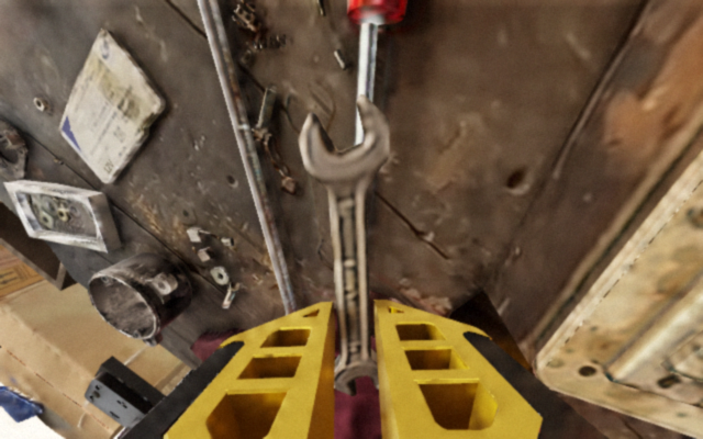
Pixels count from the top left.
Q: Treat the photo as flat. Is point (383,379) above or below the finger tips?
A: Below
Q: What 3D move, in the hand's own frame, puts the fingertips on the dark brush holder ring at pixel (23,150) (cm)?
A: left: 24.8, up: 4.3 and forward: 11.9
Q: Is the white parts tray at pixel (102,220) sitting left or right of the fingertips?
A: left
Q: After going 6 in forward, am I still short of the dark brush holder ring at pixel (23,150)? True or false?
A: False
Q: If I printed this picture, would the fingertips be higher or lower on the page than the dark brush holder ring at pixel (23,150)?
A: Lower
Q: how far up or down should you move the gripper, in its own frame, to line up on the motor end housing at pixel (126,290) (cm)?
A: down: 6.3
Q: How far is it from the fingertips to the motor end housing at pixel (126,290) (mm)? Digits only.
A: 214
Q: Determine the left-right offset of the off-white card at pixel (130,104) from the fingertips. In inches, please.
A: left: 5.3
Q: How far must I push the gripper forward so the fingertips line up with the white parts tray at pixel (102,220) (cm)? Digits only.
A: 10.0
